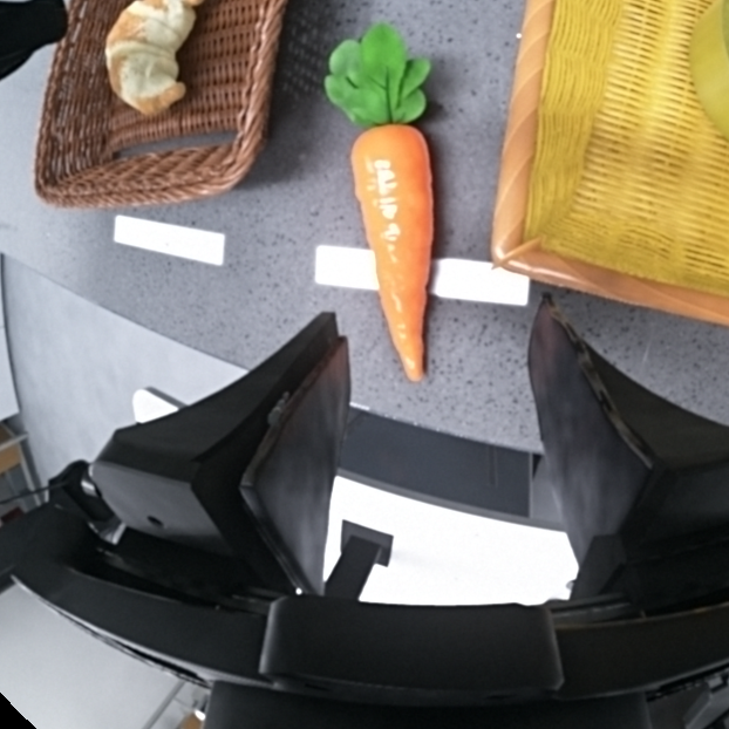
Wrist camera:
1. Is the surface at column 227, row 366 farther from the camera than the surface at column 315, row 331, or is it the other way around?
The surface at column 227, row 366 lies farther out.
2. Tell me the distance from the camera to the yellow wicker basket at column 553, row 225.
I'd estimate 6.8 inches.
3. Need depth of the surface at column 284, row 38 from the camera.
Its depth is about 8.3 inches.
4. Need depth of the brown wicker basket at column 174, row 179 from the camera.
It's roughly 7.8 inches from the lens.
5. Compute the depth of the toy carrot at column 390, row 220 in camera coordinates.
7.5 inches or so.
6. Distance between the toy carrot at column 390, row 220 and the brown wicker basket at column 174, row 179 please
It's about 4.9 inches.
